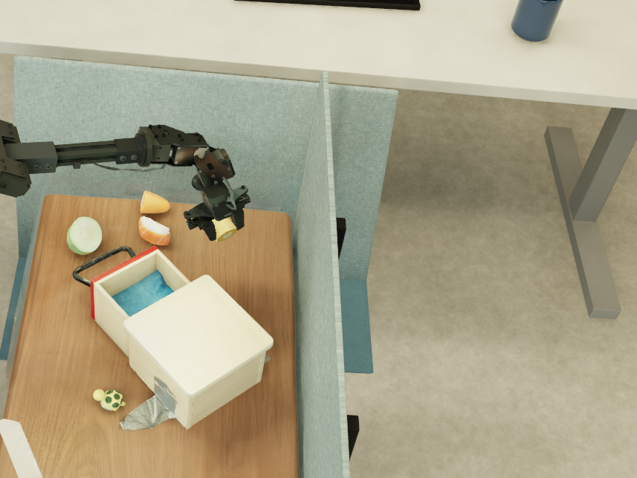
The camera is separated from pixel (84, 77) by 1.67 m.
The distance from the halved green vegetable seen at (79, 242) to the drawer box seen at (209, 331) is 0.29 m.
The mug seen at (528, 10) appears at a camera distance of 1.98 m.
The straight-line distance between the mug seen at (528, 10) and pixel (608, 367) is 0.91 m.
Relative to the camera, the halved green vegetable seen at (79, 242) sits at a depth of 1.57 m.
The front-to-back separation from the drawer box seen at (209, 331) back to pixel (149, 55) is 0.44 m.
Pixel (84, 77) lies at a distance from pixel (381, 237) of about 1.12 m.
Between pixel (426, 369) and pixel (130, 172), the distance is 0.93 m.
